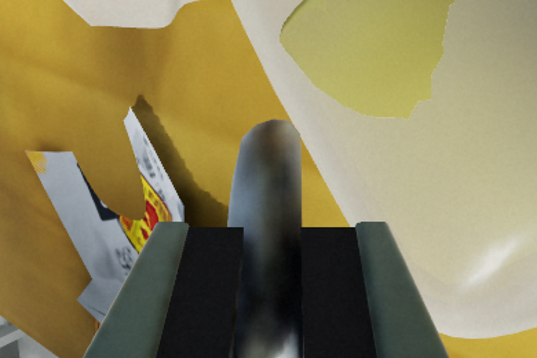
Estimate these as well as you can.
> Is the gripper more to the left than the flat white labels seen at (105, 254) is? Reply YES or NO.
NO
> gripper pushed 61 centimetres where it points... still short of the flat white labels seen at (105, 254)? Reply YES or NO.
NO
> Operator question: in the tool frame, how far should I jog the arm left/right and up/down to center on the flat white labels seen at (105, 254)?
10.3 centimetres left, then 15.6 centimetres down
